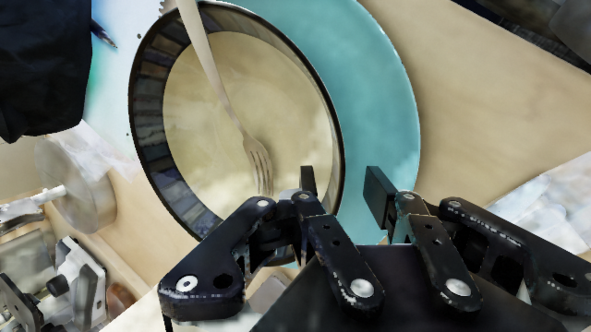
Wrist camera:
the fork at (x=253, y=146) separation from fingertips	9.6 centimetres
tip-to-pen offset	left by 23.0 centimetres / up by 9.6 centimetres / forward by 17.7 centimetres
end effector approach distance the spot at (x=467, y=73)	2.6 centimetres
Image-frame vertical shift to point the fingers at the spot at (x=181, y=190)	down
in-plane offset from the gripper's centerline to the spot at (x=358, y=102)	right by 2.3 centimetres / up by 3.8 centimetres
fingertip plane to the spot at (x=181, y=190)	8.8 centimetres
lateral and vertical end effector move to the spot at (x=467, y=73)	right by 8.4 centimetres / up by 6.1 centimetres
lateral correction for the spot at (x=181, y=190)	left
